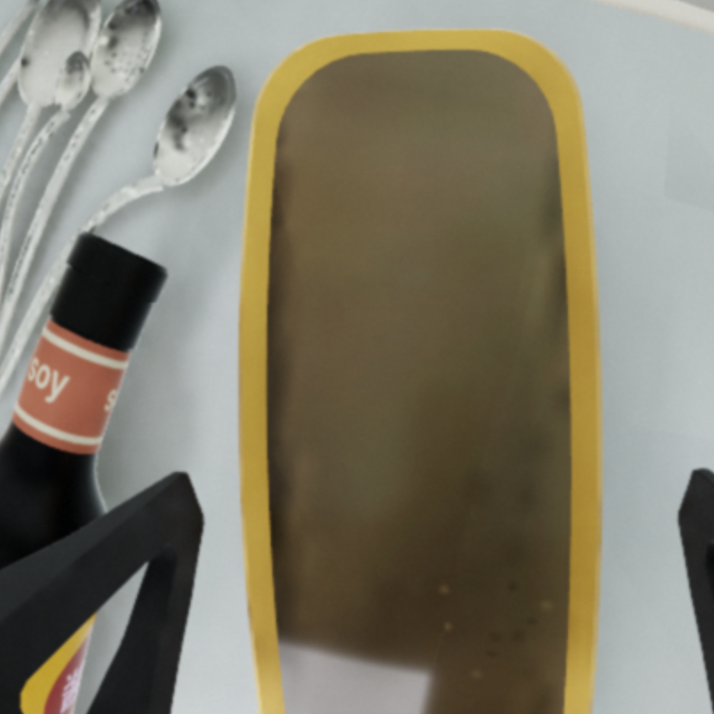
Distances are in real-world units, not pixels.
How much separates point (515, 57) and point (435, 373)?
0.070 metres

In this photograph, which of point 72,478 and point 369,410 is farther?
point 72,478

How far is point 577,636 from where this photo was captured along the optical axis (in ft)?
0.322

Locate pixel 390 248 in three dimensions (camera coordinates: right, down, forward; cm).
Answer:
(0.6, -2.1, 10.9)

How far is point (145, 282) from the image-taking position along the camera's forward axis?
0.516 feet

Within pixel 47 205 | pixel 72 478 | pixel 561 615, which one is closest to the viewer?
pixel 561 615

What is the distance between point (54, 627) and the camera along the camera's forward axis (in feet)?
0.219

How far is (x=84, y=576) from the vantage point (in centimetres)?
7.5

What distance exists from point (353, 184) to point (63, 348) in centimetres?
9.5

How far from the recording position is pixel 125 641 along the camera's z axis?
0.094m

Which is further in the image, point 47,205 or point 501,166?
point 47,205

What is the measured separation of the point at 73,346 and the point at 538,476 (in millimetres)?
125

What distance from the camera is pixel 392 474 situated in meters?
0.106

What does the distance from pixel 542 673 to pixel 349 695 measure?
0.126ft

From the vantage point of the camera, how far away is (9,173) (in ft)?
0.662

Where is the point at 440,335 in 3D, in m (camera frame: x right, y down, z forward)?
(0.015, -0.004, 0.106)

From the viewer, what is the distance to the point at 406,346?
0.107 m
